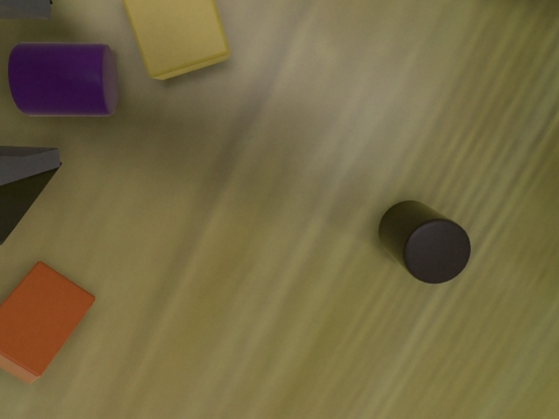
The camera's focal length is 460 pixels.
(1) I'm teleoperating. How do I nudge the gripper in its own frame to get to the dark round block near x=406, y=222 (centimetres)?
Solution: Right by 13.8 centimeters, down by 5.5 centimeters and forward by 3.9 centimeters.
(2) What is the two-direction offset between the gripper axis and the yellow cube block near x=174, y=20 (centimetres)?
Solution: Right by 4.9 centimeters and up by 2.3 centimeters.
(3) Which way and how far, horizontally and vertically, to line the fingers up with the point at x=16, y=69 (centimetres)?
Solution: Left by 0.9 centimeters and up by 0.6 centimeters.
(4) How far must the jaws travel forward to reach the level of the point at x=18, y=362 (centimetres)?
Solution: About 1.1 centimeters.
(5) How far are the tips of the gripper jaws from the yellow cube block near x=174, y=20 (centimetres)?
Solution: About 5.7 centimeters.
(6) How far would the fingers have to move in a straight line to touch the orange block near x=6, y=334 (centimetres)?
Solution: About 10.5 centimeters.
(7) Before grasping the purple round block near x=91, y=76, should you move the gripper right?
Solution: Yes.
